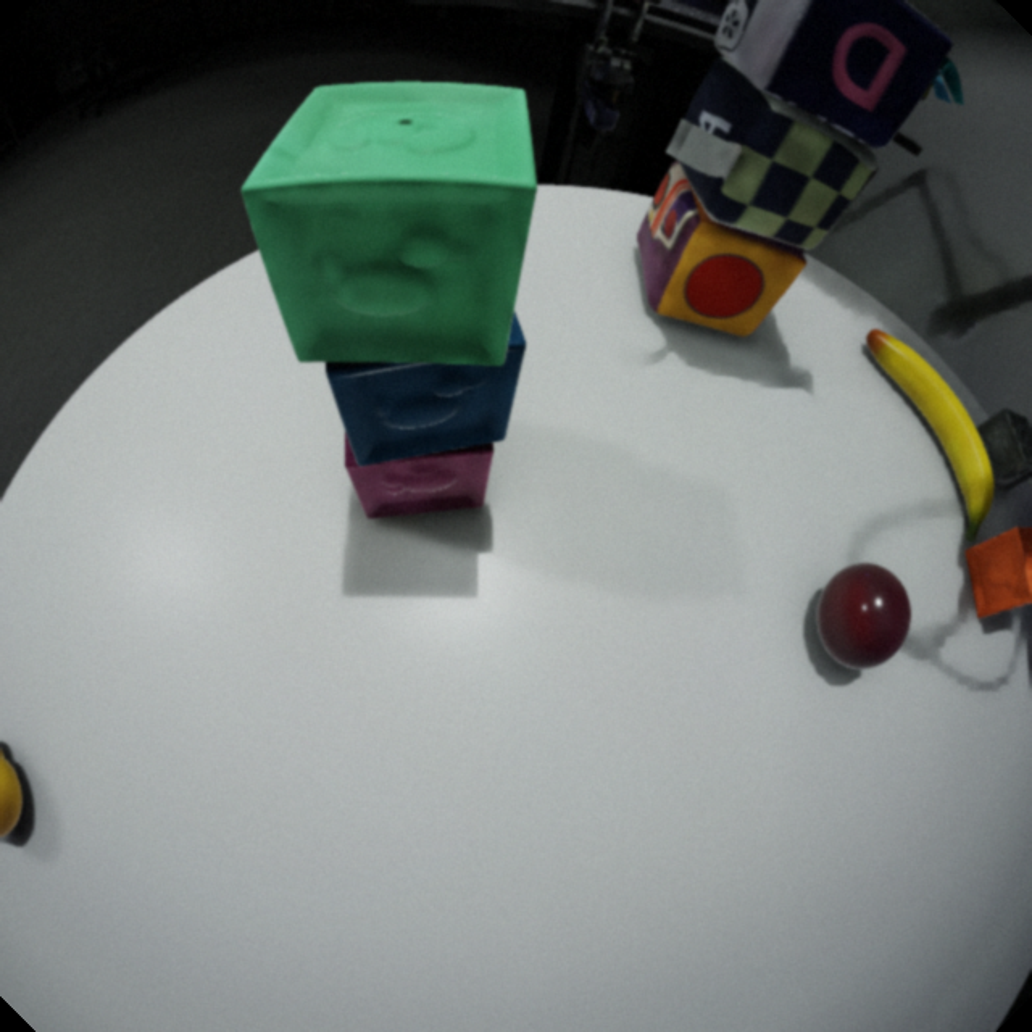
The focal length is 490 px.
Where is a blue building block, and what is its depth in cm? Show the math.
Location: (466, 408)
Opposite edges: (342, 420), (518, 373)
Span in pixels = sqrt((518 - 342)^2 + (420 - 373)^2) = 182 px
Actual span: about 5.3 cm
Distance from the camera = focal length * actual span / span in pixels = 490 * 5.3 / 182 = 14.3 cm
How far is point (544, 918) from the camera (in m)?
0.16
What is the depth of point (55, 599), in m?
0.17
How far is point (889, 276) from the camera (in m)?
1.00
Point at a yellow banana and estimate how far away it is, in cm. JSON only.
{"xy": [931, 387], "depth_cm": 27.5}
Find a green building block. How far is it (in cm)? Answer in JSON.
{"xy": [381, 210], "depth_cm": 7.6}
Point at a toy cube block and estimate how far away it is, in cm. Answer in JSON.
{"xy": [703, 263], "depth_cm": 23.3}
